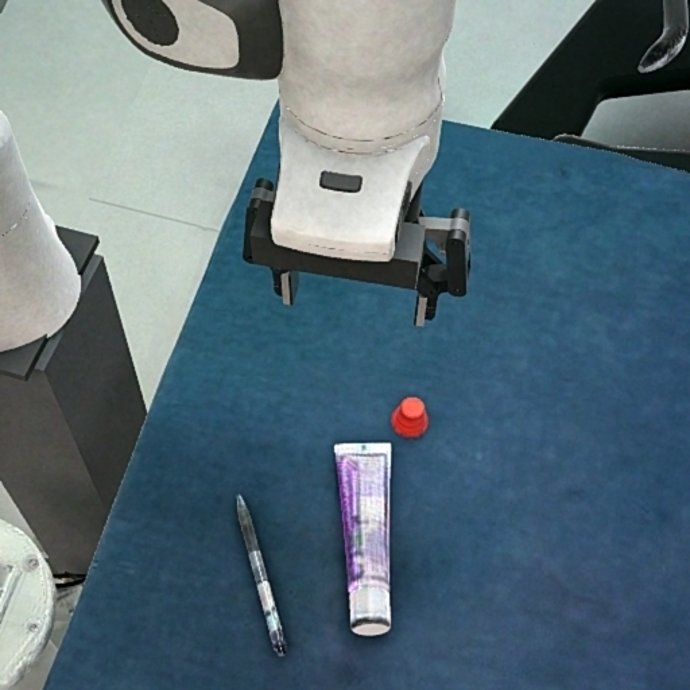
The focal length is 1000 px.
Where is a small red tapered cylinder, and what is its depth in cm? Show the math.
Position in the image: (410, 419)
Edge pixels: (410, 397), (410, 437)
Size in the image = 437 - 397 = 40 px
Actual size: about 3.8 cm
Distance from the camera = focal length * actual size / size in the image = 1000 * 3.8 / 40 = 95.0 cm
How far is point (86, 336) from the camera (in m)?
1.017
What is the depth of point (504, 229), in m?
1.038
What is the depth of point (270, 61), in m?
0.472
